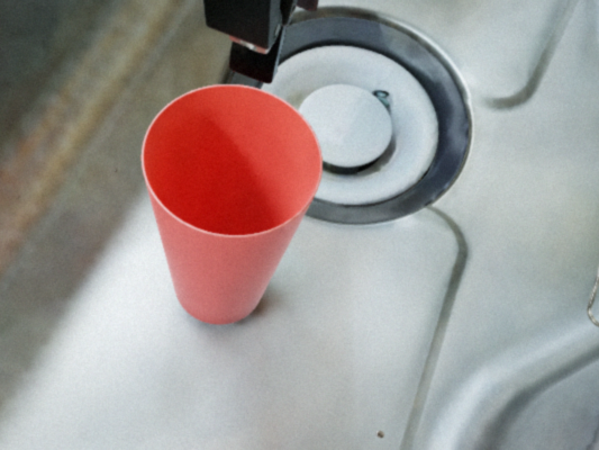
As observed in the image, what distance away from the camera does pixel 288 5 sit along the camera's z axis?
320 millimetres

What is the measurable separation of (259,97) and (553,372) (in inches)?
9.95

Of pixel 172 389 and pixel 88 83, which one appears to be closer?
pixel 172 389

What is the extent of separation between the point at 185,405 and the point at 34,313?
0.372ft

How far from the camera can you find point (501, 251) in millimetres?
567

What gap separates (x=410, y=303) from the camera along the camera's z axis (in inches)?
21.24

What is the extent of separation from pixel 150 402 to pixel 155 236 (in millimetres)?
113

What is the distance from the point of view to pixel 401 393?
20.07 inches

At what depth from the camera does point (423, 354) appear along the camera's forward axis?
522 millimetres

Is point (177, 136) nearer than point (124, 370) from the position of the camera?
Yes

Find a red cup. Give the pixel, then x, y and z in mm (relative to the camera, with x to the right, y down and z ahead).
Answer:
(252, 197), at (-29, -17, 492)

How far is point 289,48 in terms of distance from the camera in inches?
25.38

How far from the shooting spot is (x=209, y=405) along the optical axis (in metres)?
0.497

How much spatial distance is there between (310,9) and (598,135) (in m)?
0.309

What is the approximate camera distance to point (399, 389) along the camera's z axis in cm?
51.1

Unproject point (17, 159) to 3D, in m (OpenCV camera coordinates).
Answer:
(-0.186, -0.043, 0.532)

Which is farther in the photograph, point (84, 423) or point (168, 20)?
point (168, 20)

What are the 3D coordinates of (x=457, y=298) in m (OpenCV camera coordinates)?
(0.106, 0.049, 0.547)
